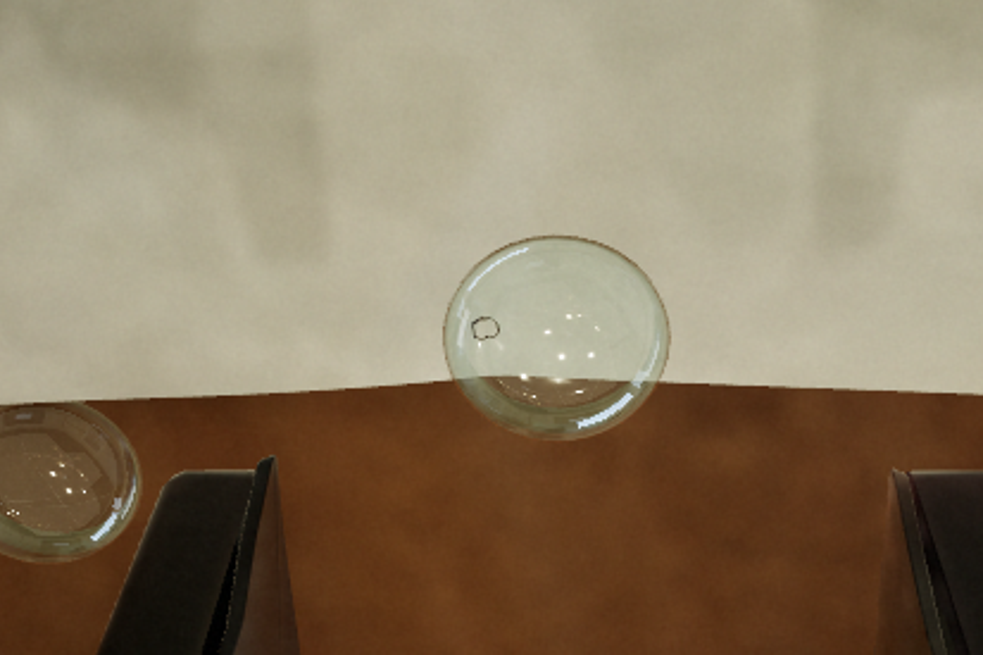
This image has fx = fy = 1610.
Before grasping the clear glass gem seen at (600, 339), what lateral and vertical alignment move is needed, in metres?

I'd say 0.001 metres to the right and 0.002 metres up.

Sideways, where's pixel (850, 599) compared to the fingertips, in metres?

0.027 metres to the right or so.

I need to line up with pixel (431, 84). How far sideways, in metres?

Roughly 0.012 metres to the left for pixel (431, 84).

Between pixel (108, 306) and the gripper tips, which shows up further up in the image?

In the image, pixel (108, 306) appears further up.

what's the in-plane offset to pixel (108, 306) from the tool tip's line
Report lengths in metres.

0.041 metres to the left and 0.003 metres up.

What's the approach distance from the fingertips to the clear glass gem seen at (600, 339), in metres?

0.027 metres or so.

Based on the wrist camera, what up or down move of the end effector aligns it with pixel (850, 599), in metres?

Estimate: 0.035 metres down.

